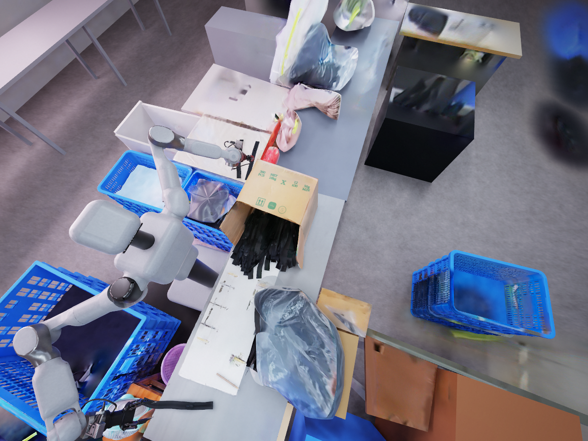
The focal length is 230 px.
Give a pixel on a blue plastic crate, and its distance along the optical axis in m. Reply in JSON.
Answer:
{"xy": [76, 279], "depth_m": 1.552}

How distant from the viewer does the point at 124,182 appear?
197.2 cm

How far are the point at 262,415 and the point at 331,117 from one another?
6.251ft

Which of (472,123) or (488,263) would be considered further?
(472,123)

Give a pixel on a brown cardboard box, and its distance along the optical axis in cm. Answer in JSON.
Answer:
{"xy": [274, 189], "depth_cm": 125.7}

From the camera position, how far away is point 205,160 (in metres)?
1.733

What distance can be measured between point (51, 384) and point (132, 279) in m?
0.427

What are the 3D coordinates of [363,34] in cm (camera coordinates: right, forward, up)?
(71.5, 240.5, 191.3)

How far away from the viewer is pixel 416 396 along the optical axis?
115.1 centimetres

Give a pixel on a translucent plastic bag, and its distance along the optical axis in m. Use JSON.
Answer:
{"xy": [283, 359], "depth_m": 1.094}

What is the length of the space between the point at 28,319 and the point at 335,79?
9.464ft

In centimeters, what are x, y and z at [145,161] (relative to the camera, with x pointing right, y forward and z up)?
(-125.8, 198.9, 49.7)

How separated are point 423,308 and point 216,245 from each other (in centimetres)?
179.3

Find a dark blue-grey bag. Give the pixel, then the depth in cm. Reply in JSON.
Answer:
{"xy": [331, 59], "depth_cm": 197.2}

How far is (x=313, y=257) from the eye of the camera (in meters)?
1.429

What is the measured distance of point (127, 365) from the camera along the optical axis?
142.5 centimetres

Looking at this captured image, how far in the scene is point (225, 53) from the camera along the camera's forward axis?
8.823 feet

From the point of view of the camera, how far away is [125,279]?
95.6 cm

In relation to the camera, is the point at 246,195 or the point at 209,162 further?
the point at 209,162

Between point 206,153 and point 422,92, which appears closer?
point 206,153

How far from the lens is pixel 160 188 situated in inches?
75.88
